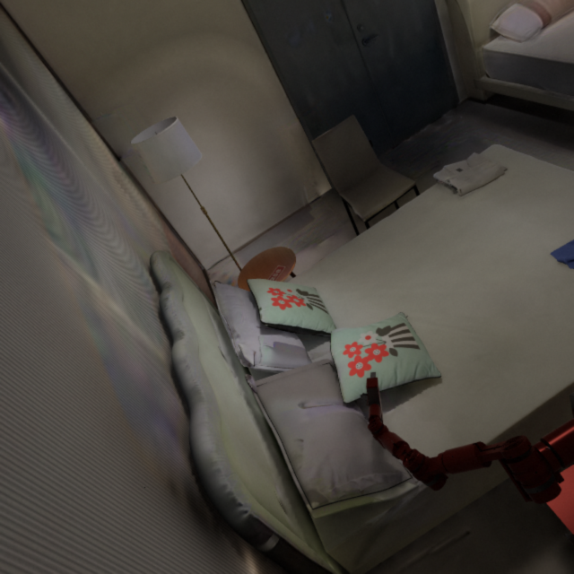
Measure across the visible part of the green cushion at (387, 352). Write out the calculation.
Actual size ≈ 39.1 cm
Edge pixels: (335, 368), (423, 343)
Size in the image = √((423 − 335)² + (368 − 343)²) = 91 px
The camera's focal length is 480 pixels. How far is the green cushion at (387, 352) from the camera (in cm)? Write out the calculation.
Distance = focal length × actual size / size in the image = 480 × 39.1 / 91 = 206.2 cm
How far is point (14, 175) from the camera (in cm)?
153.6
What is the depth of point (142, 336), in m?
1.736
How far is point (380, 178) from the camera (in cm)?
340.6
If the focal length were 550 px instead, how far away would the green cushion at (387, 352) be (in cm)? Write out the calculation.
Distance = focal length × actual size / size in the image = 550 × 39.1 / 91 = 236.3 cm
